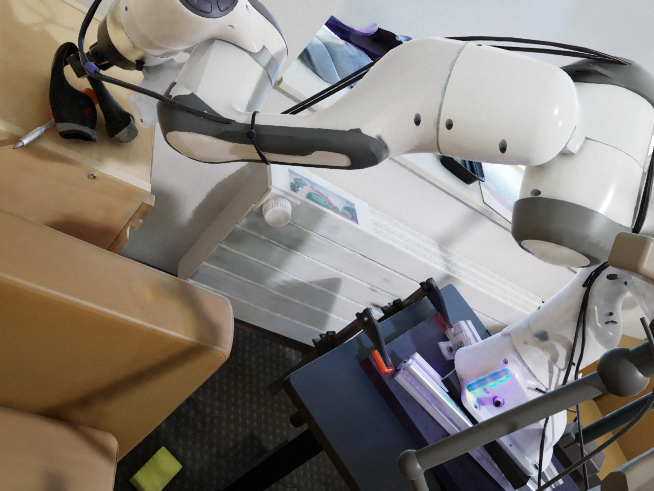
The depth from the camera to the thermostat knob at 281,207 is 1.4 metres.
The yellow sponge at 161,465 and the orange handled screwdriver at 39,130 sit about 0.9 metres from each other.
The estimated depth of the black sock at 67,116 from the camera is 0.9 metres.
